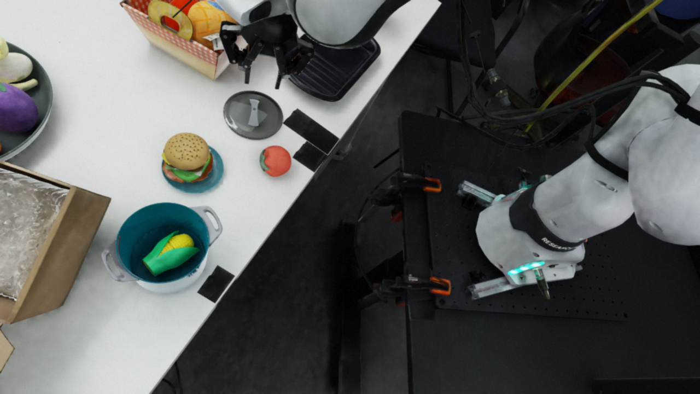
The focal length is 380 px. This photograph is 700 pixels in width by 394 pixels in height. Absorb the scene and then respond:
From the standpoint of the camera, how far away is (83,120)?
0.63m

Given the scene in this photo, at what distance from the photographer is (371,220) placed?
5.293 feet

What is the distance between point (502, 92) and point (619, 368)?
63.9 centimetres

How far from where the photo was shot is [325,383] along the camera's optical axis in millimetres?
1291

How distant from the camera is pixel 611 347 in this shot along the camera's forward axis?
0.77m

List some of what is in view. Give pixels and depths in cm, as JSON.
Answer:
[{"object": "toy corn", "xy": [170, 249], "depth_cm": 54.9}, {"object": "toy hamburger", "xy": [178, 155], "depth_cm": 58.5}, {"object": "brown cardboard box", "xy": [63, 262], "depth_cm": 47.2}]

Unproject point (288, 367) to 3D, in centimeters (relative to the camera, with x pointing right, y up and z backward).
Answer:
(-20.4, -56.5, -127.5)

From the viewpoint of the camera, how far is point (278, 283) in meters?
1.38

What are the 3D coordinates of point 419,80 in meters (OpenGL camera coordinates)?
(0.376, 0.627, -2.074)

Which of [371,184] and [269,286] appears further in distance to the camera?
[371,184]

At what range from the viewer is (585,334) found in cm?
76.9

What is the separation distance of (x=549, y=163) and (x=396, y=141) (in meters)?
0.95

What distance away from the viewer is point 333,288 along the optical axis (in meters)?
1.44

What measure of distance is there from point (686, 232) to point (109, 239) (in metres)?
0.73

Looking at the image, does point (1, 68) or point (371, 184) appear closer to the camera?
point (1, 68)

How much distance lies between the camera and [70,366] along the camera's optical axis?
491mm

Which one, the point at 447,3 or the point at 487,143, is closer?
the point at 487,143

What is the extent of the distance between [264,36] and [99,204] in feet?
1.03
